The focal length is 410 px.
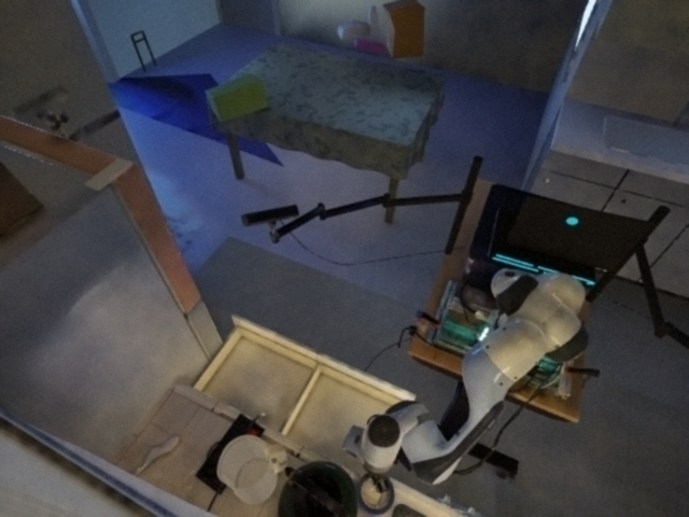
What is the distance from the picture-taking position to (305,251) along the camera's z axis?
298.5 centimetres

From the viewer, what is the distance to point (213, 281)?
2794mm

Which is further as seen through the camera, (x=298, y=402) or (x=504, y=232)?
(x=504, y=232)

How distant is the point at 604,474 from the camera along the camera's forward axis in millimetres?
2044

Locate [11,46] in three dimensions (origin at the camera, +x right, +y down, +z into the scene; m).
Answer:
(-1.155, -0.733, 1.422)

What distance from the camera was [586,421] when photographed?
221.3 cm

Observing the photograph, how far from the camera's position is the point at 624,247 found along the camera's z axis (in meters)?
1.368

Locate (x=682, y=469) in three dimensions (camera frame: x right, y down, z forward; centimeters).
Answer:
(169.9, 106.0, 206.6)

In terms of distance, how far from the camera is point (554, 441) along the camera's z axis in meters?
2.145

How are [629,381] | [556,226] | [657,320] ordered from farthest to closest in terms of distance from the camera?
[629,381] > [556,226] > [657,320]

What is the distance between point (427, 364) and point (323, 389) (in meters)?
0.408

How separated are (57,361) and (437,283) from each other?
133.0 cm

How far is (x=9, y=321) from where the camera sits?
786mm

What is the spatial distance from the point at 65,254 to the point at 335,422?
1012 mm

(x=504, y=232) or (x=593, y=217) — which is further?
(x=504, y=232)

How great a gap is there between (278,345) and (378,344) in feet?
3.414

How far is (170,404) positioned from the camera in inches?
51.93
